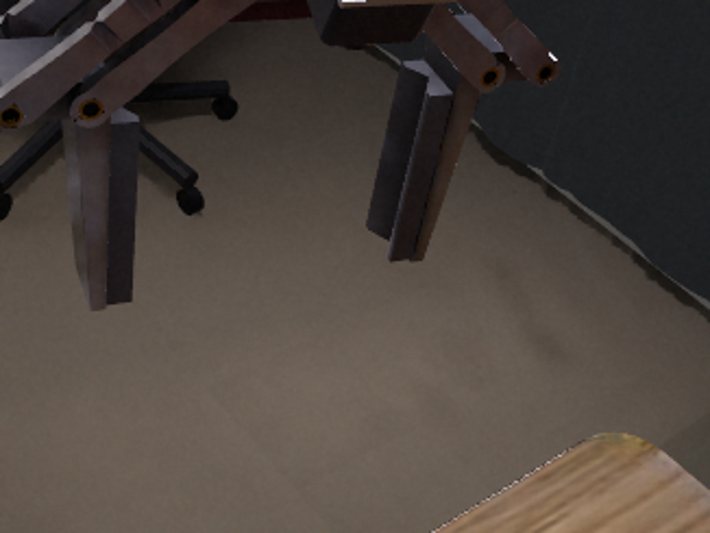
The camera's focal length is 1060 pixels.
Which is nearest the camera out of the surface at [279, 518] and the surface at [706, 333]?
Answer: The surface at [279, 518].
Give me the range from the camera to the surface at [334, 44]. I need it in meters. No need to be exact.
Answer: 0.2 metres.
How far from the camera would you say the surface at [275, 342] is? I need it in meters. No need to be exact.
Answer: 1.9 metres.
